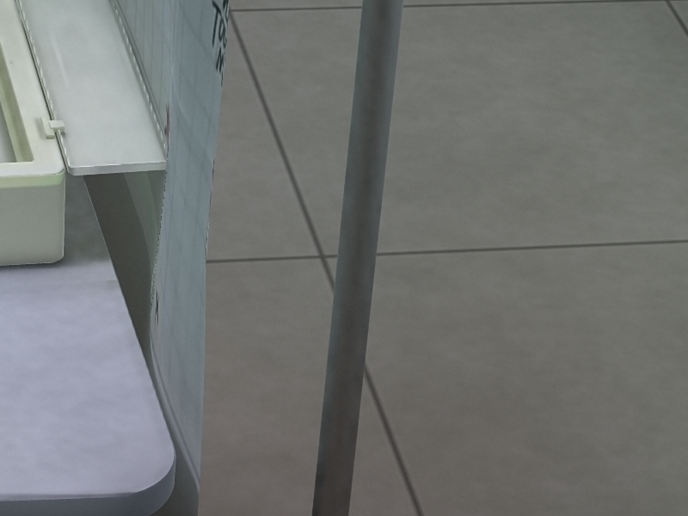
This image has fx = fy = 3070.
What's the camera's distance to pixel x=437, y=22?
It's about 4.03 metres away.

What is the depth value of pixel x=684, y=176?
I'd estimate 3.75 metres.

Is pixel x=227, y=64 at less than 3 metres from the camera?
No

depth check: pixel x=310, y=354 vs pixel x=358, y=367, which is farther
Pixel x=310, y=354 sits farther back.

